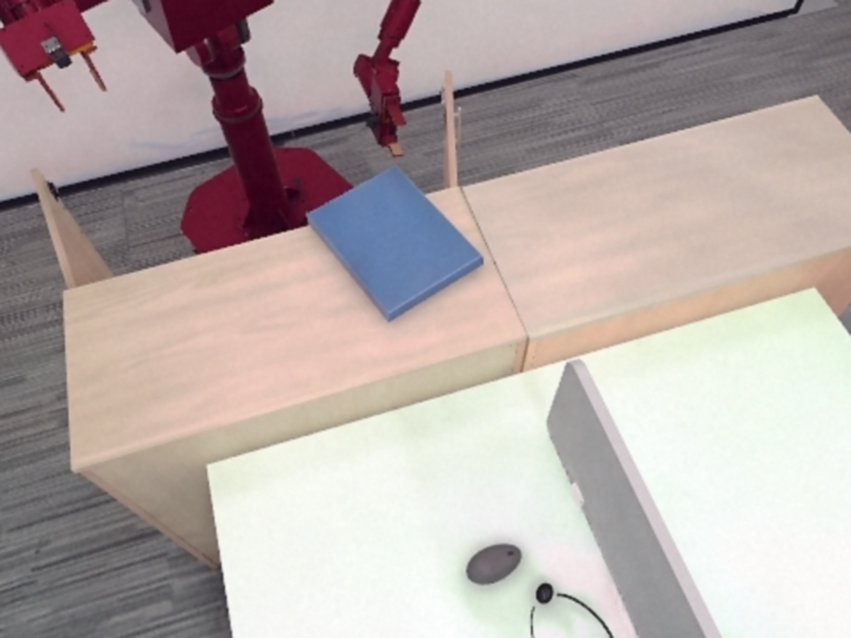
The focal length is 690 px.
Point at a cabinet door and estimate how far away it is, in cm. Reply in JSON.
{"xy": [69, 253], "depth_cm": 157.8}
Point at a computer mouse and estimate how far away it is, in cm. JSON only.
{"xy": [494, 565], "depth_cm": 123.9}
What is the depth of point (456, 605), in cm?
124.3
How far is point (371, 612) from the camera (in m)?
1.244
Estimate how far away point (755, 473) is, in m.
1.342
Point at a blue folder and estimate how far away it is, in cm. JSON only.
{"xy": [366, 224], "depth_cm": 146.4}
